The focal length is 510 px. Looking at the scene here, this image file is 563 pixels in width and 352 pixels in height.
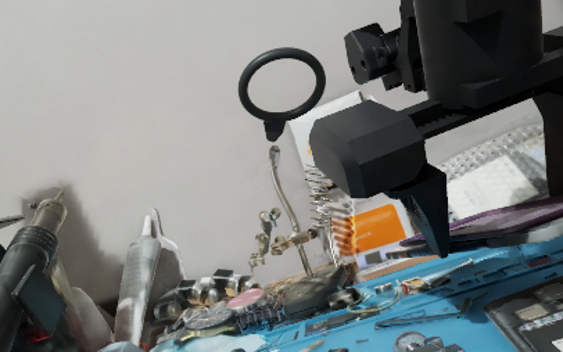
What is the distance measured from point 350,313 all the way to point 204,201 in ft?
0.806

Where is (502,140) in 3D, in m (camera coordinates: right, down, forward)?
(0.231, -0.036, 0.551)

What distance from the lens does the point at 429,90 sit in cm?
27.8

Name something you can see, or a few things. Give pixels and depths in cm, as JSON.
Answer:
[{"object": "glue tube", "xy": [136, 262], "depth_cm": 56.0}]

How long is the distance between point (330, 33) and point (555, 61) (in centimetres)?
34.3

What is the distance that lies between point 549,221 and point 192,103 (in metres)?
0.429

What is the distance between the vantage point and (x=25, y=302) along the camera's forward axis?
1.103 ft

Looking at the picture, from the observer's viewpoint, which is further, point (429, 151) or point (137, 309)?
point (429, 151)

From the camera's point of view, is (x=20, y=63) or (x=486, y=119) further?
(x=20, y=63)

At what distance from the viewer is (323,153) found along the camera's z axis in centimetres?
26.8

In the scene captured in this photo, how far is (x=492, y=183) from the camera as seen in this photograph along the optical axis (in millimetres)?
526

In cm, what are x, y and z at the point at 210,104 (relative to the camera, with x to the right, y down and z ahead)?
(-8.2, -8.1, 58.9)

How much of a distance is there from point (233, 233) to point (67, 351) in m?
0.218

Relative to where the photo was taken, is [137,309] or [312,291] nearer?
[312,291]

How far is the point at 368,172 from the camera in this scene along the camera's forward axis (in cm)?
24.1

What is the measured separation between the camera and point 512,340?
0.259 meters

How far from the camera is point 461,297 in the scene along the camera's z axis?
38.2cm

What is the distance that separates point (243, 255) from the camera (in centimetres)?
59.5
